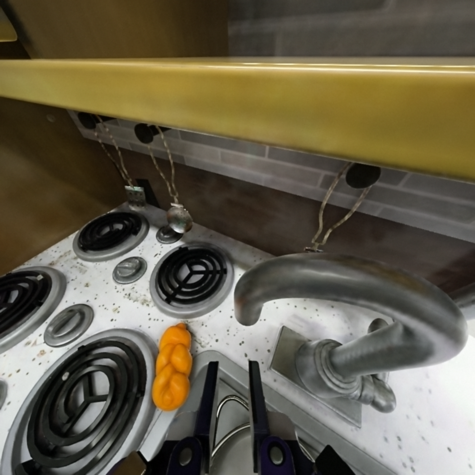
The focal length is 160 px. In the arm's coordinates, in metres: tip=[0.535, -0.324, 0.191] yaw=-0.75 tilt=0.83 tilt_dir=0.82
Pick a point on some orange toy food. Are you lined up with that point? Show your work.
Orange toy food: pixel (168, 370)
Where the gripper would land if lowered vertically: (235, 377)
Gap right in the picture ≈ -0.071 m
Gap up in the picture ≈ 0.005 m
Picture right, in the arm's axes = (cos(yaw), sin(yaw)) = (cos(-0.75), sin(-0.75)) = (0.732, -0.682)
Picture up, in the arm's axes = (-sin(yaw), cos(yaw)) = (0.682, 0.732)
Move = gap right · picture right + gap up · picture up = -0.071 · (0.732, -0.682) + 0.005 · (0.682, 0.732) = (-0.049, 0.052) m
Target = tip + move = (0.535, -0.324) + (-0.049, 0.052) = (0.486, -0.272) m
Distance to move = √((-0.049)² + 0.052²) = 0.071 m
Lined up (within 0.02 m)? 0.071 ≥ 0.02, so no
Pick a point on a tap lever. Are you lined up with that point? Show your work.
Tap lever: pixel (370, 391)
Where the gripper would land if lowered vertically: (235, 377)
Gap right in the picture ≈ 0.117 m
Gap up in the picture ≈ -0.010 m
Picture right, in the arm's axes = (cos(yaw), sin(yaw)) = (cos(-0.75), sin(-0.75)) = (0.732, -0.682)
Picture up, in the arm's axes = (-sin(yaw), cos(yaw)) = (0.682, 0.732)
Move = gap right · picture right + gap up · picture up = 0.117 · (0.732, -0.682) + (-0.010) · (0.682, 0.732) = (0.079, -0.087) m
Target = tip + move = (0.535, -0.324) + (0.079, -0.087) = (0.614, -0.411) m
Distance to move = √(0.079² + (-0.087)²) = 0.118 m
Lined up (within 0.02 m)? 0.118 ≥ 0.02, so no
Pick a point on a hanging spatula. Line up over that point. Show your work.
Hanging spatula: pixel (130, 188)
Where the gripper would land if lowered vertically: (235, 377)
Gap right in the picture ≈ -0.171 m
Gap up in the picture ≈ 0.232 m
Picture right, in the arm's axes = (cos(yaw), sin(yaw)) = (cos(-0.75), sin(-0.75)) = (0.732, -0.682)
Picture up, in the arm's axes = (-sin(yaw), cos(yaw)) = (0.682, 0.732)
Move = gap right · picture right + gap up · picture up = -0.171 · (0.732, -0.682) + 0.232 · (0.682, 0.732) = (0.033, 0.286) m
Target = tip + move = (0.535, -0.324) + (0.033, 0.286) = (0.568, -0.038) m
Distance to move = √(0.033² + 0.286²) = 0.288 m
Lined up before moving (within 0.02 m)? 0.288 ≥ 0.02, so no
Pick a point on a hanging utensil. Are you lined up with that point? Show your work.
Hanging utensil: pixel (364, 192)
Where the gripper would land if lowered vertically: (235, 377)
Gap right in the picture ≈ 0.095 m
Gap up in the picture ≈ 0.099 m
Picture right, in the arm's axes = (cos(yaw), sin(yaw)) = (cos(-0.75), sin(-0.75)) = (0.732, -0.682)
Picture up, in the arm's axes = (-sin(yaw), cos(yaw)) = (0.682, 0.732)
Move = gap right · picture right + gap up · picture up = 0.095 · (0.732, -0.682) + 0.099 · (0.682, 0.732) = (0.137, 0.008) m
Target = tip + move = (0.535, -0.324) + (0.137, 0.008) = (0.672, -0.316) m
Distance to move = √(0.137² + 0.008²) = 0.137 m
Lined up (within 0.02 m)? 0.137 ≥ 0.02, so no
